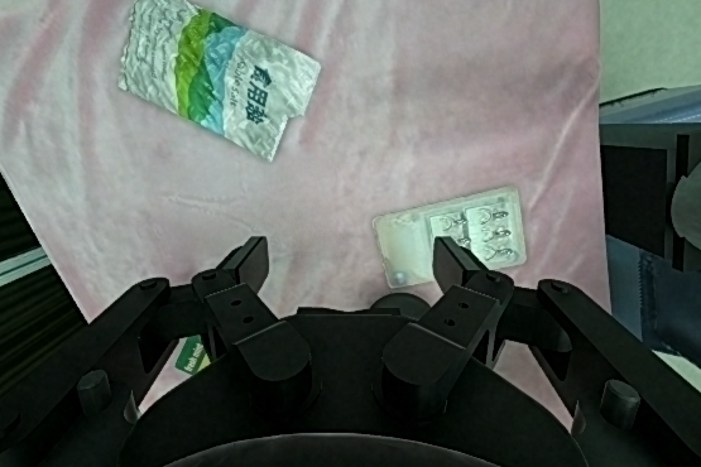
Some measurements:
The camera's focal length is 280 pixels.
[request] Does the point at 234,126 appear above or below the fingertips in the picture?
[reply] above
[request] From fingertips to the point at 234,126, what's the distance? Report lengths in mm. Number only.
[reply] 246
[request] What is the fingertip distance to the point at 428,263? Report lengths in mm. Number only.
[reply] 252
